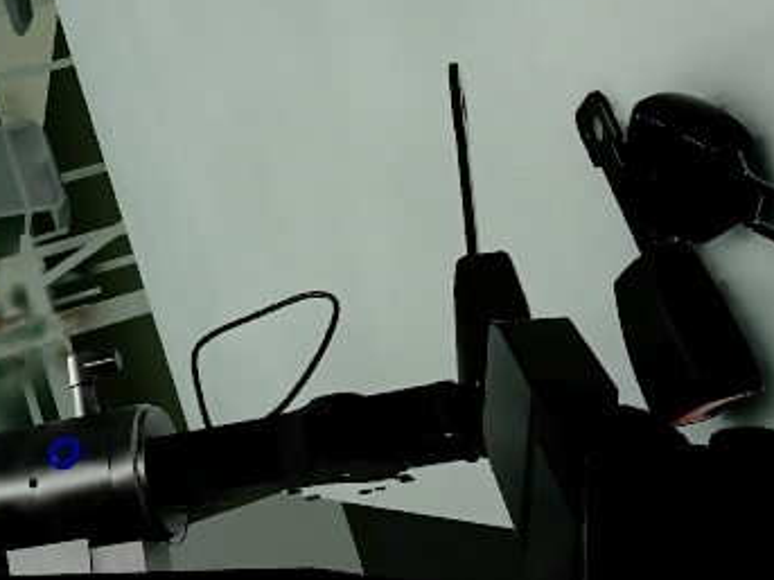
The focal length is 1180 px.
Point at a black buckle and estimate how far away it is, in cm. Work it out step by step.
Pixel: (691, 168)
Endpoints: (713, 238), (742, 124)
Size in pixels = √((742 − 713)² + (238 − 124)²) = 118 px
True size ≈ 4.7 cm
Distance = focal length × true size / size in pixels = 1180 × 4.7 / 118 = 47.0 cm
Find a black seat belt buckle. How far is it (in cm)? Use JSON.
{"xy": [495, 280], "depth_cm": 44.2}
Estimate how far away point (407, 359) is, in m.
0.906
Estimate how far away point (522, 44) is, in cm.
60.8
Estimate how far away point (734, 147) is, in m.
0.450
